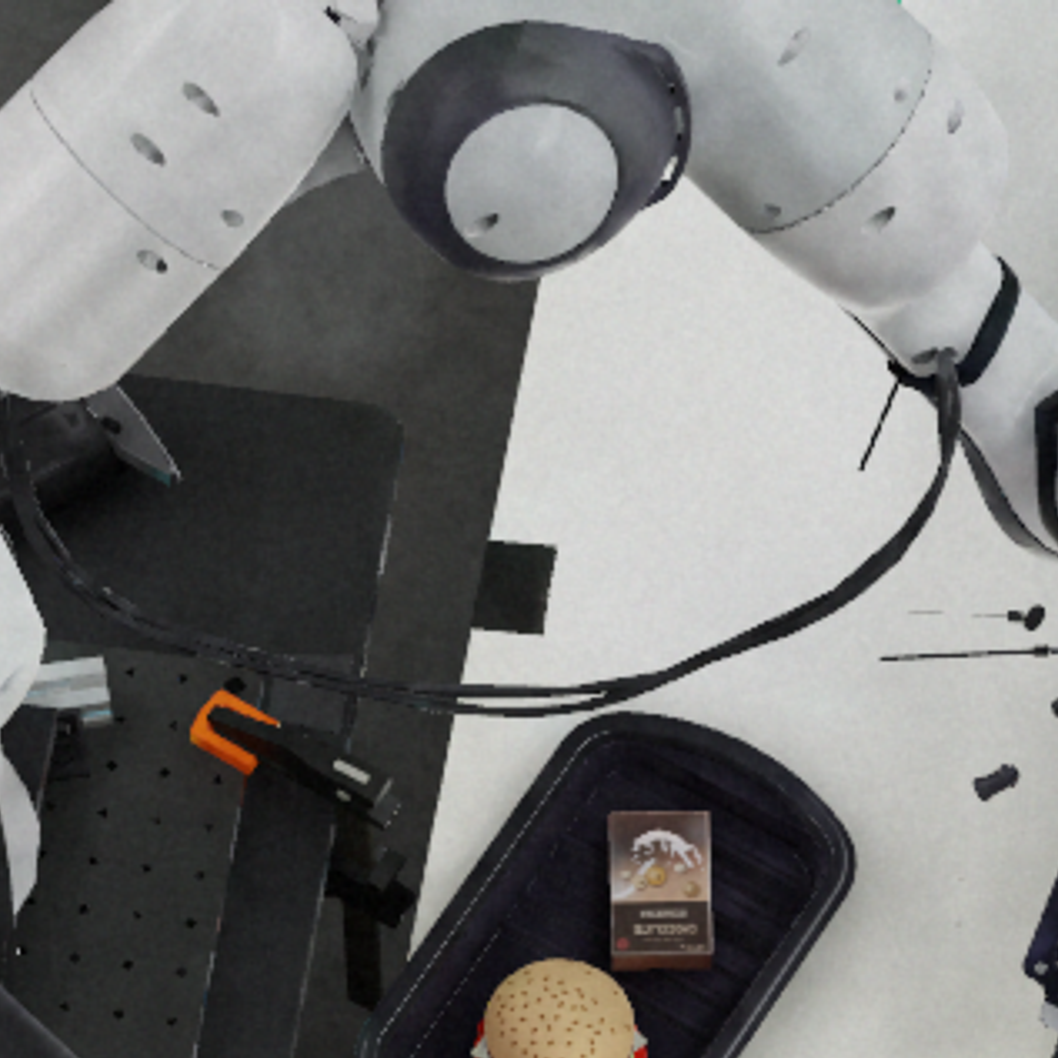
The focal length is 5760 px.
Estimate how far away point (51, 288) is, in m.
2.301
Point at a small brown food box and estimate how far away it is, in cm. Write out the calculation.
Position in the image: (642, 909)
Edge pixels: (660, 811), (660, 967)
Apparent span = 967 - 811 = 156 px
True span ~ 7.7 cm
Distance from the camera = focal length * true span / apparent span = 5760 * 7.7 / 156 = 284.3 cm
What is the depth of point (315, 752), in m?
2.696
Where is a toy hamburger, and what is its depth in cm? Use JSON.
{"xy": [585, 1049], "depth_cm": 261.2}
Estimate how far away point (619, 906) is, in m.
2.693
